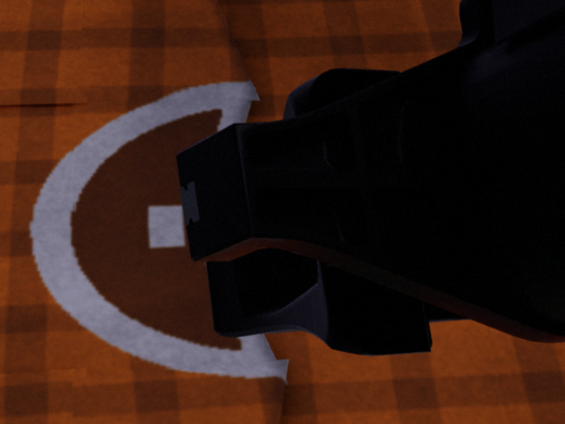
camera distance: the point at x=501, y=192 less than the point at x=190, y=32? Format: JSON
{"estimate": true}
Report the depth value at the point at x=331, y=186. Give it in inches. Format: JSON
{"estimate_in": 12}
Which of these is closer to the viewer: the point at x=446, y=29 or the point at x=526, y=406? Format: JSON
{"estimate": "point at x=526, y=406"}
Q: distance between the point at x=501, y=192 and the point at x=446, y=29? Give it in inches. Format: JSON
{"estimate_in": 17}
